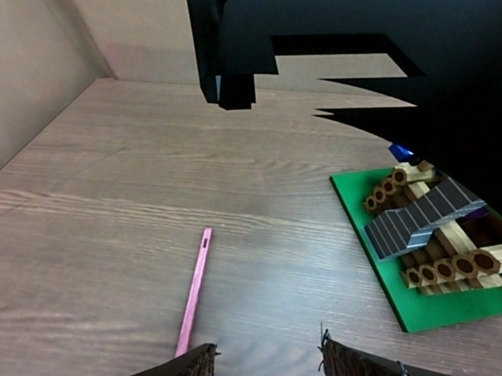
Input: For alignment with the log located at (x=425, y=168), what lateral step should the arm take?
Output: Right by 18.7 centimetres
Input: What's the gripper-frame vertical offset between the gripper's line and the wooden log wall located at (x=495, y=257)?
Output: Up by 3.0 centimetres
Input: Tell me if the surface at (x=303, y=185) is further right than the fingers.
Output: Yes
